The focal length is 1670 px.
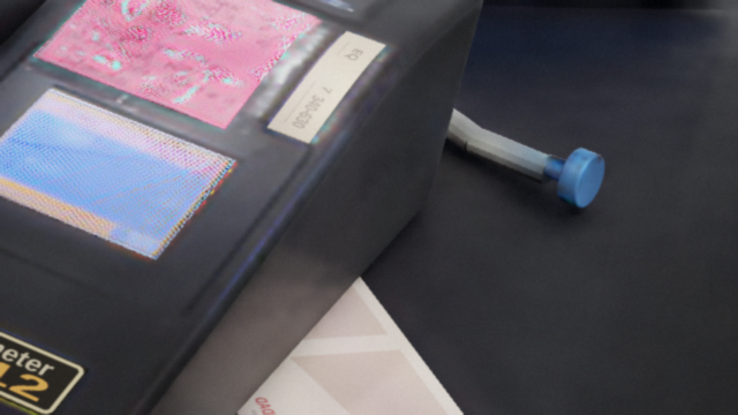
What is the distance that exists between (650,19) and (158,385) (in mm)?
599

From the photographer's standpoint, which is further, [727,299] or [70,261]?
[727,299]

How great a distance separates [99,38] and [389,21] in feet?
0.348

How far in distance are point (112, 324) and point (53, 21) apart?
143 millimetres

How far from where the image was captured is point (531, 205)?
28.91 inches

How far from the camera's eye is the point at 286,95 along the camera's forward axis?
21.90 inches

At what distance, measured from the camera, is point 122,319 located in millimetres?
475

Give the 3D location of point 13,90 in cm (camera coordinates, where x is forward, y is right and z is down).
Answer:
(54.4, -11.6, -3.8)

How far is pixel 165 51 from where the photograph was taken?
0.565 meters

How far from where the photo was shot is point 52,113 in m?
0.537

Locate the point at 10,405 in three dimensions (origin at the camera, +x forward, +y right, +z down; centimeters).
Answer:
(44.6, -9.6, 5.3)

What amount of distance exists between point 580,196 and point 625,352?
10.5 centimetres

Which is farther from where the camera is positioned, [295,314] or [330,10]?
[330,10]

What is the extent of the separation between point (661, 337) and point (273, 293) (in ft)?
0.644

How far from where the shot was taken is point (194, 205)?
0.513 meters

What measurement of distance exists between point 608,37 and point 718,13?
0.385 feet

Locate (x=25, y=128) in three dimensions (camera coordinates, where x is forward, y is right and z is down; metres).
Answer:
(0.530, -0.109, -0.025)

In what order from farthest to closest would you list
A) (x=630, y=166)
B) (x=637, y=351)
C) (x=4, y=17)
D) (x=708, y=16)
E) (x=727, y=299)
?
(x=708, y=16)
(x=630, y=166)
(x=727, y=299)
(x=637, y=351)
(x=4, y=17)

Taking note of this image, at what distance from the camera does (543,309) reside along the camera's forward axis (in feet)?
2.152

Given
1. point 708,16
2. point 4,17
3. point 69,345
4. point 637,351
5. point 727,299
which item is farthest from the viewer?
point 708,16

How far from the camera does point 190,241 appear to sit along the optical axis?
0.502 meters

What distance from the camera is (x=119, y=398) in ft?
1.485
